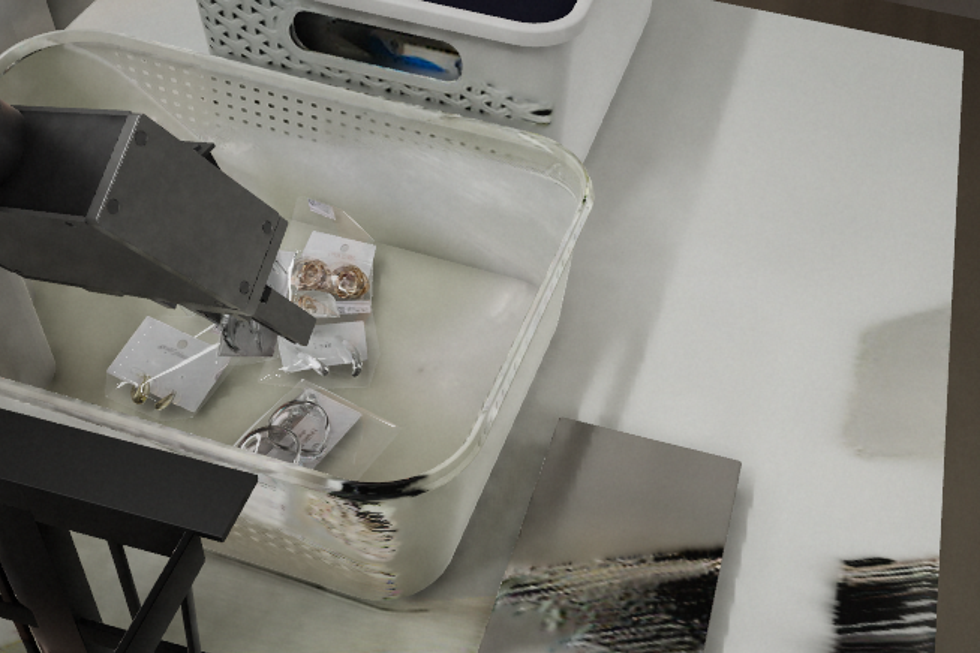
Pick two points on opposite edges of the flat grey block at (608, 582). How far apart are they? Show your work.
True size ≈ 10.6 cm
Edges: (511, 555), (711, 611)
Size in the image = √((711 - 511)² + (611 - 555)²) = 208 px
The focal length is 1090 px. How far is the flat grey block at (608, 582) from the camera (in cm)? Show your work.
Depth = focal length × true size / size in the image = 1090 × 10.6 / 208 = 55.5 cm
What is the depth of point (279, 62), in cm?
67.3
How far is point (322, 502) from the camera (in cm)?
49.3
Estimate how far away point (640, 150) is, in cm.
82.7
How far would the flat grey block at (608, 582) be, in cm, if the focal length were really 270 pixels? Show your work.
Depth = focal length × true size / size in the image = 270 × 10.6 / 208 = 13.8 cm
